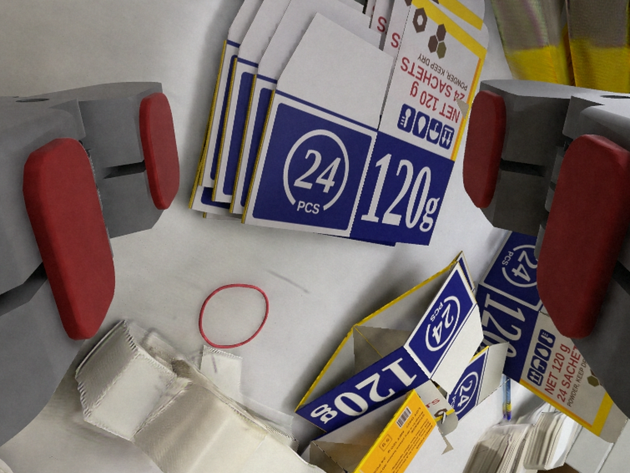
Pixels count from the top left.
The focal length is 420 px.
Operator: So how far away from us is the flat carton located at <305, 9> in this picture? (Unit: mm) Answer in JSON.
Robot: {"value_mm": 208}
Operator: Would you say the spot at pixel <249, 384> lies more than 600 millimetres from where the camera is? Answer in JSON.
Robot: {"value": false}
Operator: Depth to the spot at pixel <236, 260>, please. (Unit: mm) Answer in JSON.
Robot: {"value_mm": 253}
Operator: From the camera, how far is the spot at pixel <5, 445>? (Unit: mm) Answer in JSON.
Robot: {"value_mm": 204}
